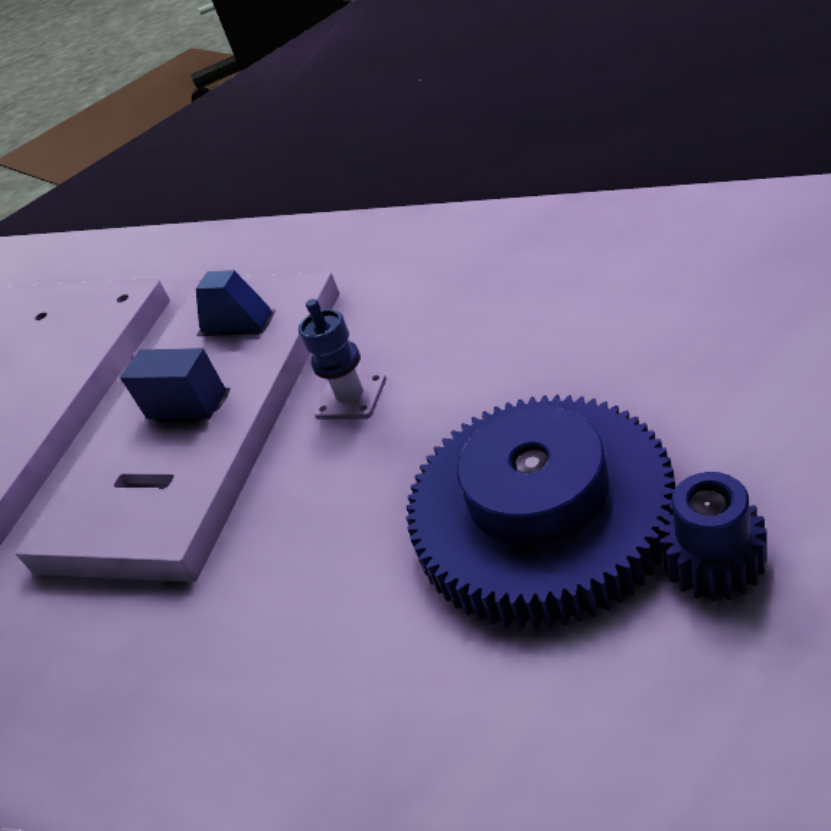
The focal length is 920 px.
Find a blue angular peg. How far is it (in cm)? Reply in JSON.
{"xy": [218, 290], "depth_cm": 27.4}
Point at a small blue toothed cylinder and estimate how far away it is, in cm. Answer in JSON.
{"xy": [688, 559], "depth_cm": 18.9}
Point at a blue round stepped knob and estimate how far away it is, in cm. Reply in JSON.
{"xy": [341, 352], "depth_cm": 24.8}
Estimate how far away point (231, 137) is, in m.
0.43
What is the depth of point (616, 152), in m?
0.35
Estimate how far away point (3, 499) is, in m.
0.25
